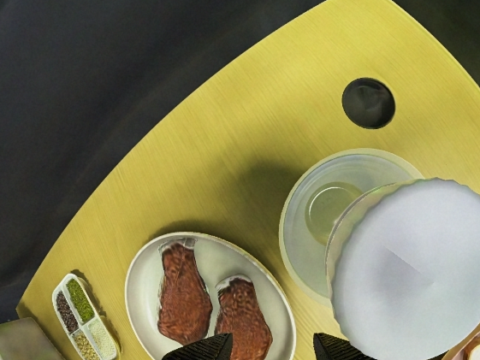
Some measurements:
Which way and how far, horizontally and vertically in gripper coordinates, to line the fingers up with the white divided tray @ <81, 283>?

Left 30.1 cm, then down 6.0 cm

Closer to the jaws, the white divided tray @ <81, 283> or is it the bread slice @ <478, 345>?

The bread slice

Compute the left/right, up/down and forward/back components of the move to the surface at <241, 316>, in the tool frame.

Left 3.3 cm, then down 3.5 cm, then forward 8.3 cm

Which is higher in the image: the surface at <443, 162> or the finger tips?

The surface at <443, 162>

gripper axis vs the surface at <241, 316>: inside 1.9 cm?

No

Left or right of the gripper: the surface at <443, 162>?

Right

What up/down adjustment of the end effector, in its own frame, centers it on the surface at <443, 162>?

Up 12.3 cm

